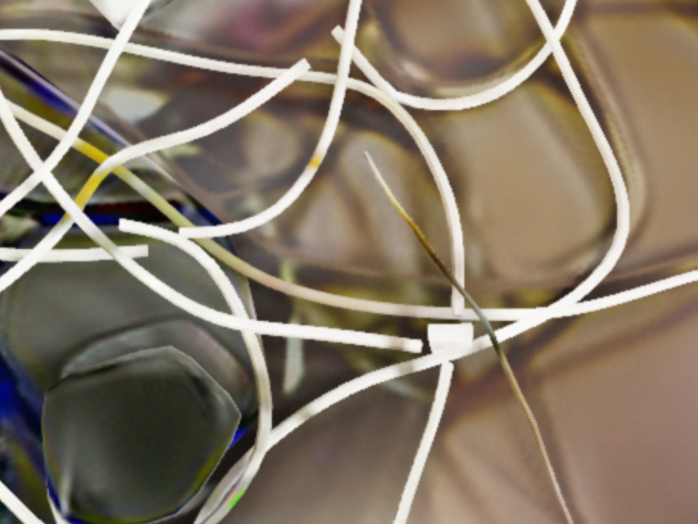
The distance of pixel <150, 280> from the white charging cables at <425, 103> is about 13 centimeters.
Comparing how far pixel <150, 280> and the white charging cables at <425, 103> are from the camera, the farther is the white charging cables at <425, 103>.
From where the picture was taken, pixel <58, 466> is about 28 centimeters away.
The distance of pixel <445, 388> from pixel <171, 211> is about 12 centimeters.
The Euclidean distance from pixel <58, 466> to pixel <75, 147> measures 12 centimeters.
